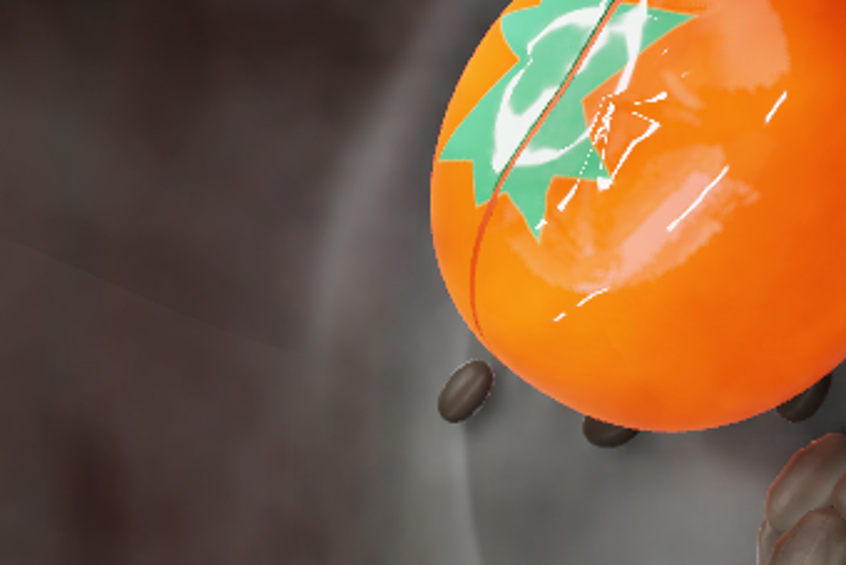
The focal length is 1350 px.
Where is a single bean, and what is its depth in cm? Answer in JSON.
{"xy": [466, 392], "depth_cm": 19.8}
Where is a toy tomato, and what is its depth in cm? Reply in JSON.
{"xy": [640, 270], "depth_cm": 13.6}
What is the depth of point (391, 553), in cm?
19.6
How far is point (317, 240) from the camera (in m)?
0.216
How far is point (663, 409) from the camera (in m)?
0.150
